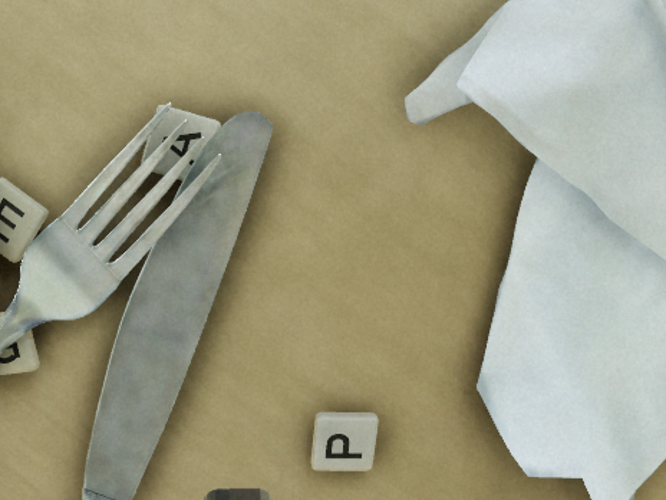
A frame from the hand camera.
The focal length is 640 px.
Prompt: What distance separates the tile seen at 352,451 from the camera?
A: 129 millimetres
B: 88 millimetres
C: 190 millimetres
Response: C

Prompt: Checking: how far is the point at 266,81 from my camera right now?
A: 565 millimetres
B: 1015 millimetres
C: 175 millimetres
D: 314 millimetres
Response: C

Prompt: Find the distance between the point at 96,456 and the camera.
A: 179 millimetres
B: 367 millimetres
C: 750 millimetres
D: 88 millimetres
Response: A

Prompt: how far away is the point at 570,461 from the camera in this shot
A: 121 millimetres
B: 79 millimetres
C: 186 millimetres
Response: C

Prompt: Estimate the distance that separates the tile seen at 352,451 and the silver knife seen at 139,405.
A: 41 millimetres
B: 102 millimetres
C: 65 millimetres
Response: C

Prompt: How much distance separates the camera from the silver knife seen at 139,405?
A: 277 millimetres
B: 179 millimetres
C: 431 millimetres
D: 669 millimetres
Response: B

Prompt: Tell me the distance from the viewpoint to the point at 283,131.
A: 88 millimetres
B: 44 millimetres
C: 178 millimetres
Response: C

Prompt: Depth estimate for the point at 579,262, please.
A: 185 millimetres
B: 105 millimetres
Response: A

